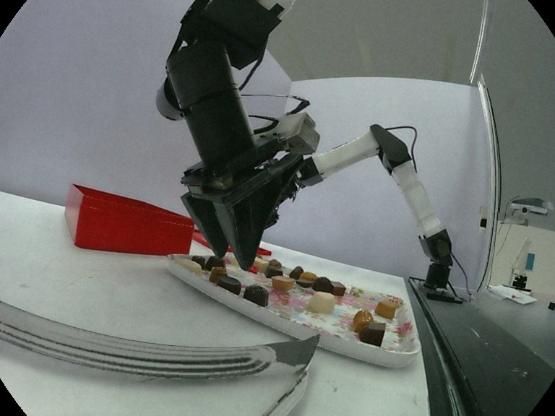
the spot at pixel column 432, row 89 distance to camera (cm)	78.2
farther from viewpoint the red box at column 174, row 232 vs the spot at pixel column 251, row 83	spot at pixel column 251, row 83
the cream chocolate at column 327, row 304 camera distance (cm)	22.8
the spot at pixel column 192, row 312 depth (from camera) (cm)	16.7
